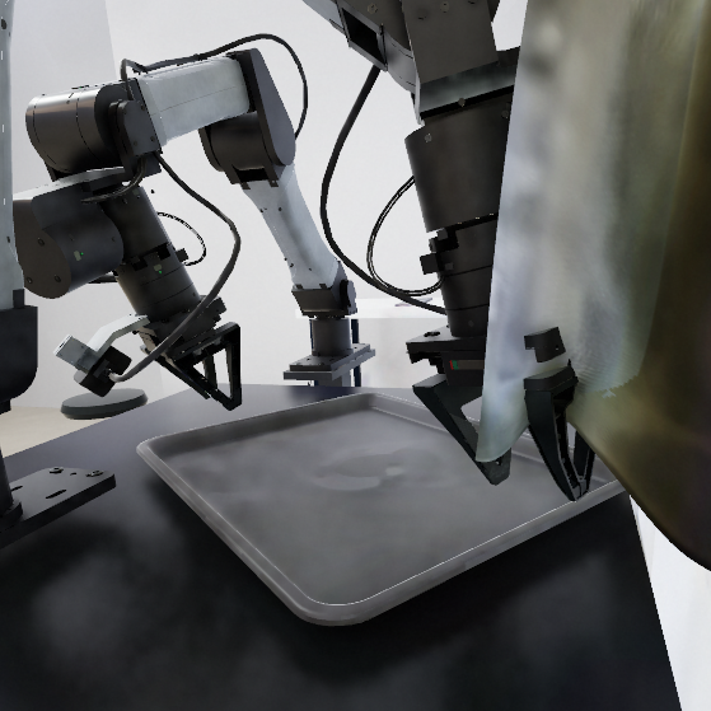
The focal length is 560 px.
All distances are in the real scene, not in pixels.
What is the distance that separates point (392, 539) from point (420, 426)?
0.791ft

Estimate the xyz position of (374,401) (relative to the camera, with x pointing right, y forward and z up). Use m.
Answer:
(0.024, 0.663, -0.057)

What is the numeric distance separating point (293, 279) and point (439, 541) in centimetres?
57.0

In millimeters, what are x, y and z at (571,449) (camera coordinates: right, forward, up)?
(178, 439, -78)

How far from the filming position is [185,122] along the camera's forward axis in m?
0.55

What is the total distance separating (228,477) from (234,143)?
0.40 meters

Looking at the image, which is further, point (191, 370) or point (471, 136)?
point (191, 370)

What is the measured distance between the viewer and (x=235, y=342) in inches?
20.39

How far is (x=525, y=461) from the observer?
46.5cm

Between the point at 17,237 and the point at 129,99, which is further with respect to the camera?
the point at 129,99

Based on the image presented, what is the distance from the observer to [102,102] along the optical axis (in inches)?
17.26

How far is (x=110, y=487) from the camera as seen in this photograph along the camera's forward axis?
16.87 inches

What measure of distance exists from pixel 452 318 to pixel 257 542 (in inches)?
7.63

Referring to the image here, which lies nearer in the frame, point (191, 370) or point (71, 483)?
point (71, 483)

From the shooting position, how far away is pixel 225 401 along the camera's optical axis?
53.4cm

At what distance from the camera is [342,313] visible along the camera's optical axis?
89.1 centimetres

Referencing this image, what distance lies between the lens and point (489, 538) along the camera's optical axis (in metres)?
0.34

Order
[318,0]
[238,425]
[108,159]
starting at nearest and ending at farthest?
[318,0]
[108,159]
[238,425]

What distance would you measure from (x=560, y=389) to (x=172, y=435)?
412 mm

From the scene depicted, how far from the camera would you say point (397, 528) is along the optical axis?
364 millimetres

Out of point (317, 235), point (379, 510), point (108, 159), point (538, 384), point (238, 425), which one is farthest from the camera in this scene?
point (317, 235)

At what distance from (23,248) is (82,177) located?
0.08m

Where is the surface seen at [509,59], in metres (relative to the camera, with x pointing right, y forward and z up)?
(0.071, 0.259, 0.133)
